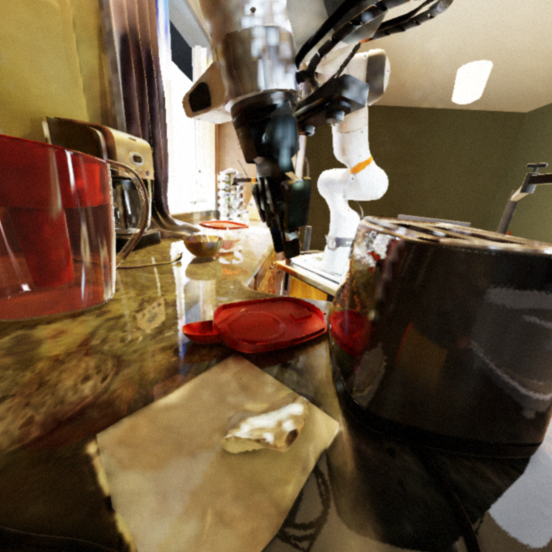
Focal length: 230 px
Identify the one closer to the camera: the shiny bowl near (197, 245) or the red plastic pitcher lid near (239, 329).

red plastic pitcher lid

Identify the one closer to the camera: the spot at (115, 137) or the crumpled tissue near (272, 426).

crumpled tissue near (272, 426)

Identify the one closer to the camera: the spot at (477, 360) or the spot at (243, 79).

spot at (477, 360)

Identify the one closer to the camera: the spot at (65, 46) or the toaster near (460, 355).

toaster near (460, 355)

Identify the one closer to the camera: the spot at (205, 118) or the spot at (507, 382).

spot at (507, 382)

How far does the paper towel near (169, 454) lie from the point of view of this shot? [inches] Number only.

7.4

